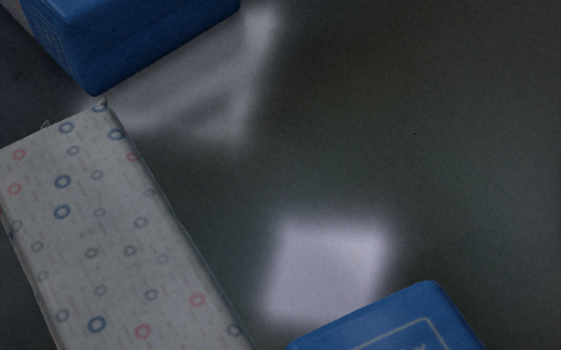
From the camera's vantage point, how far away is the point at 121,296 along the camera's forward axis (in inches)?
20.19

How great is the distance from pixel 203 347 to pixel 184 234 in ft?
0.234

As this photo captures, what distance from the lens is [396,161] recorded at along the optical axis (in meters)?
0.751

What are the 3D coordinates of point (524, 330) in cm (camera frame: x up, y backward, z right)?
(-9.6, -65.2, 15.1)

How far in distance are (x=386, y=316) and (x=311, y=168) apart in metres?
0.281

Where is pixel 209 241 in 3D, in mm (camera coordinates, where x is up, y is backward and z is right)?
(-47, -726, -50)

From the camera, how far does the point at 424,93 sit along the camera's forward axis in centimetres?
79.1

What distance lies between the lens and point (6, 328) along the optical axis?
70.0cm

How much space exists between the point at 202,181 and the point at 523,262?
236mm

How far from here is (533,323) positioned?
0.654m

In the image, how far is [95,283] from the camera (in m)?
0.520

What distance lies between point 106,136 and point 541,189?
1.016 ft

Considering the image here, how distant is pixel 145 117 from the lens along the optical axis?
81.3 centimetres

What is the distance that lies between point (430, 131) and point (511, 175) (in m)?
0.069

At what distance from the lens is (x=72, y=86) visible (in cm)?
84.7

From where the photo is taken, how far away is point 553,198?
0.713m

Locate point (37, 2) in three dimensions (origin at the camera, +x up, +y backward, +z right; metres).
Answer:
(0.135, -0.798, -0.190)
